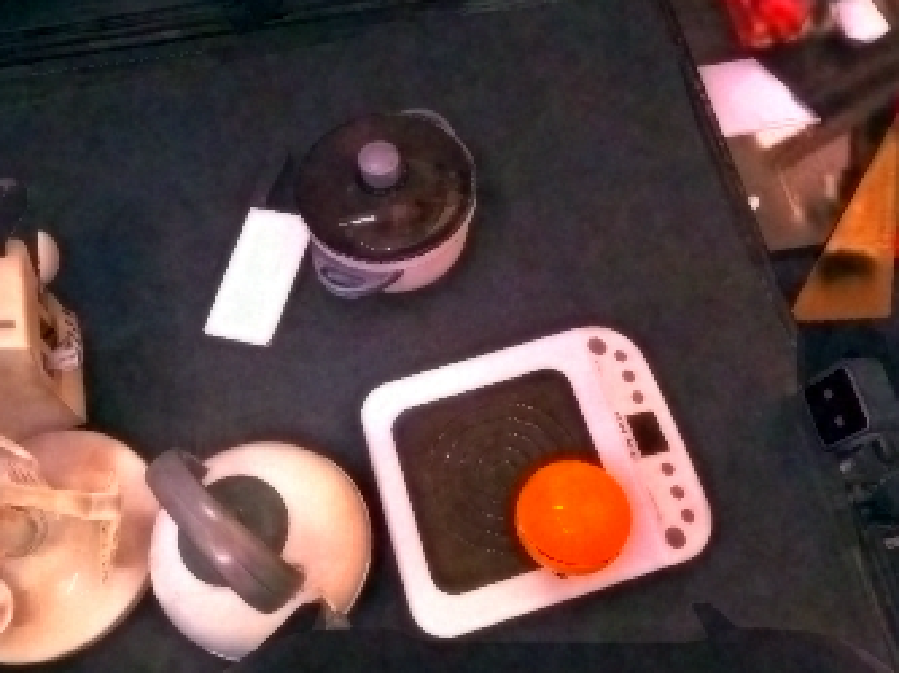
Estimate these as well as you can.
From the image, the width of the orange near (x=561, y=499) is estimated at 58 mm.
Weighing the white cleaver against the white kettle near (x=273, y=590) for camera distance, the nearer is the white kettle.
